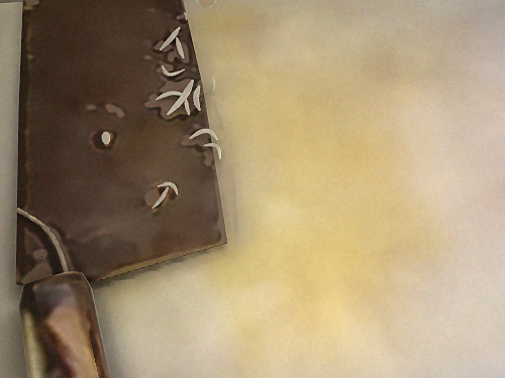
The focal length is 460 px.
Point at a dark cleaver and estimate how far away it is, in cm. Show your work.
Position in the image: (120, 156)
Endpoints: (17, 188), (218, 188)
Apparent span = 218 − 17 = 201 px
True span ≈ 11.5 cm
Depth = focal length × true span / apparent span = 460 × 11.5 / 201 = 26.3 cm
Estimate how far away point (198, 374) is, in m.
0.240
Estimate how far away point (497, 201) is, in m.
0.273
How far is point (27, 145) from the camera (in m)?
0.275
